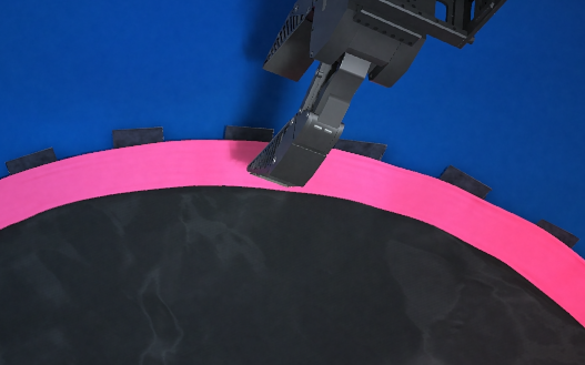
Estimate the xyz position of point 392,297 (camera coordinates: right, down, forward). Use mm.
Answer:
(67, 77, 1325)

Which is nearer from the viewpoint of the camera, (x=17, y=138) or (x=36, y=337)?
(x=36, y=337)

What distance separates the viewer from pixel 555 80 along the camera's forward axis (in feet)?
4.73

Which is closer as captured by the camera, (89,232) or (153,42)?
(89,232)

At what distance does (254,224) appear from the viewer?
1.37 m

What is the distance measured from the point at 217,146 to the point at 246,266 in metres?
0.10

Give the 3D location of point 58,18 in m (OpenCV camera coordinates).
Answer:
(-0.175, -0.123, 1.481)

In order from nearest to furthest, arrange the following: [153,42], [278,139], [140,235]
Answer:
[278,139], [140,235], [153,42]

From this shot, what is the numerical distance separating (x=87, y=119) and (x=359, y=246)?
227mm

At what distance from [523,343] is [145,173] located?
0.29m

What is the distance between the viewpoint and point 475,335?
1312 millimetres

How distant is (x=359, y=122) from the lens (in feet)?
4.67

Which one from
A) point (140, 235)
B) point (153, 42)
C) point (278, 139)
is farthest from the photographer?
point (153, 42)

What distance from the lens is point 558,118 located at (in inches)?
55.99

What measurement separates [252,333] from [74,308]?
12.2 centimetres

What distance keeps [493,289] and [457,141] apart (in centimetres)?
13.1

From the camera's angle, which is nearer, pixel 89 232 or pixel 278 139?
pixel 278 139

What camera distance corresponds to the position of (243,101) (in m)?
1.44

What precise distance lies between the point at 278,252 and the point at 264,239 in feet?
0.05

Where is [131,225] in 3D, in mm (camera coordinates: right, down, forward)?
(-111, 30, 1367)

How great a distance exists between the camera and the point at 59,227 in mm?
1368

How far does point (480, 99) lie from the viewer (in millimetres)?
1433

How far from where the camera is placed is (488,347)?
131.0cm
